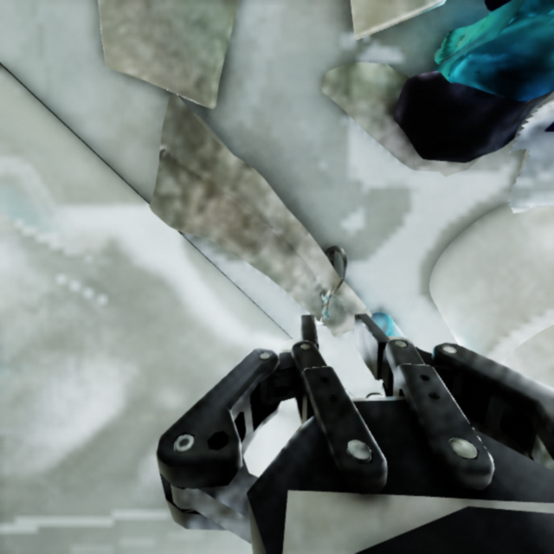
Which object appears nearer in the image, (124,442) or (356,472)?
(356,472)

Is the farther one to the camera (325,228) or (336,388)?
(325,228)

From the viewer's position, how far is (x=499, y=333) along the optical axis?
135 millimetres

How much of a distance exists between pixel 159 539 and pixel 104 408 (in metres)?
0.05

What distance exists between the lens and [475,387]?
11.0 cm

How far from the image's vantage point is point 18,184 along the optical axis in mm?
104

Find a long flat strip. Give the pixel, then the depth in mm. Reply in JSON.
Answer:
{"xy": [272, 239], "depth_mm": 161}

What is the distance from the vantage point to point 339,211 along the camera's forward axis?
6.44 inches

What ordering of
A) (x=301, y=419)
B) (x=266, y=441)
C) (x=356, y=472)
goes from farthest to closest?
(x=266, y=441)
(x=301, y=419)
(x=356, y=472)

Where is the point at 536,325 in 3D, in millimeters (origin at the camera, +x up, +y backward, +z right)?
(-23, -124, 122)

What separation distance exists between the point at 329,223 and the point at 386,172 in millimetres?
43

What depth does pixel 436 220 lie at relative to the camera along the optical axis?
0.546ft

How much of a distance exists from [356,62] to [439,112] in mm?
40

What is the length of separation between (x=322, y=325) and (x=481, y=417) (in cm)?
13.5

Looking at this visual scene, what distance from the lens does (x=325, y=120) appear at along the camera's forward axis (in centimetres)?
13.1

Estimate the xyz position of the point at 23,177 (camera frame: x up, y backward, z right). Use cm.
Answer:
(4.0, -10.7, -10.2)

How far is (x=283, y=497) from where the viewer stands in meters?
0.06

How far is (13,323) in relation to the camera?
86 millimetres
